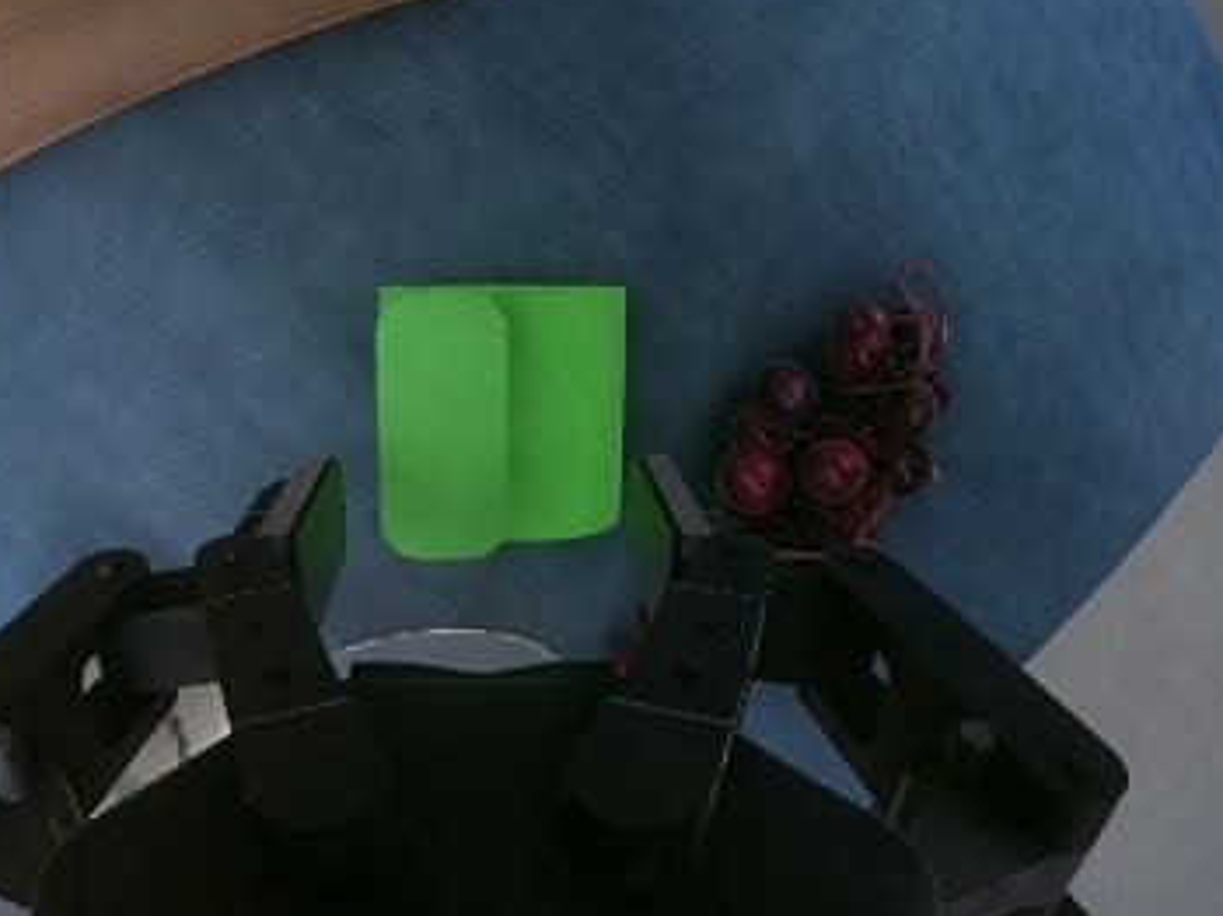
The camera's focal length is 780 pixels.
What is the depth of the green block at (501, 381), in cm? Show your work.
Real size ≈ 5.8 cm
Edges: (501, 286), (501, 541)
Size in the image = 541 − 286 = 255 px
Depth = focal length × real size ÷ size in the image = 780 × 5.8 ÷ 255 = 17.7 cm
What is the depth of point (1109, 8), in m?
0.206
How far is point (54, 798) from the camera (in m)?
0.069
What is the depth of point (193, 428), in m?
0.219
